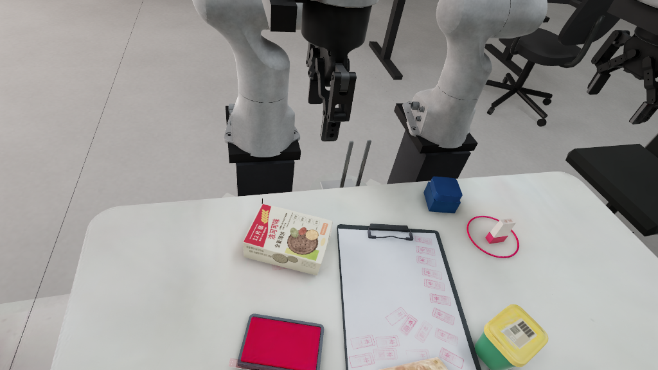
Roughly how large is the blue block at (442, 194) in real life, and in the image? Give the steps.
Physical span ~ 8.1 cm
Edges: (441, 212), (444, 177)
Span in the image = sqrt((444 - 441)**2 + (212 - 177)**2) = 35 px
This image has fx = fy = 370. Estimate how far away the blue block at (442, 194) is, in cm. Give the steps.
Depth = focal length * physical span / span in the image = 370 * 8.1 / 35 = 85.6 cm
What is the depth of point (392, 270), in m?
0.709
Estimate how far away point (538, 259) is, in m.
0.785
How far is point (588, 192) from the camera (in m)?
0.973
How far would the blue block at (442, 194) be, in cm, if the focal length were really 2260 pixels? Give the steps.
Depth = focal length * physical span / span in the image = 2260 * 8.1 / 35 = 523.0 cm
